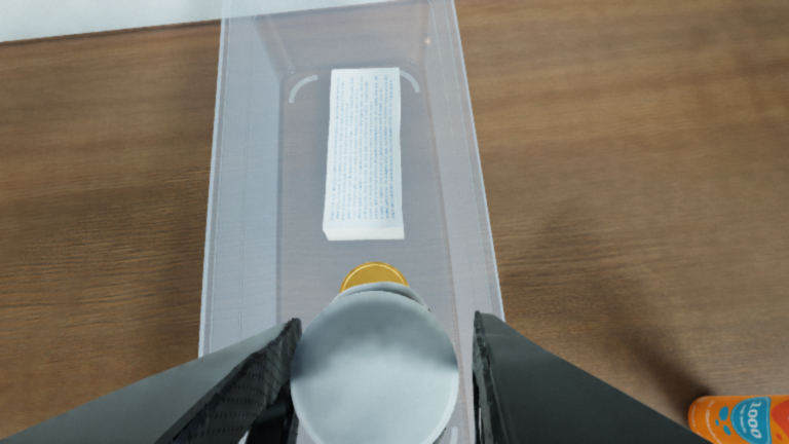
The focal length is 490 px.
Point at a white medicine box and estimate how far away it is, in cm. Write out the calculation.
Pixel: (369, 121)
Edge pixels: (327, 154), (400, 153)
Span in pixels = √((400 - 327)² + (154 - 153)²) = 73 px
Actual span ≈ 4.8 cm
Distance from the camera = focal length · actual span / span in pixels = 490 · 4.8 / 73 = 32.2 cm
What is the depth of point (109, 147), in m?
0.36
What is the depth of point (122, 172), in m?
0.36
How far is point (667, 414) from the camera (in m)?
0.29
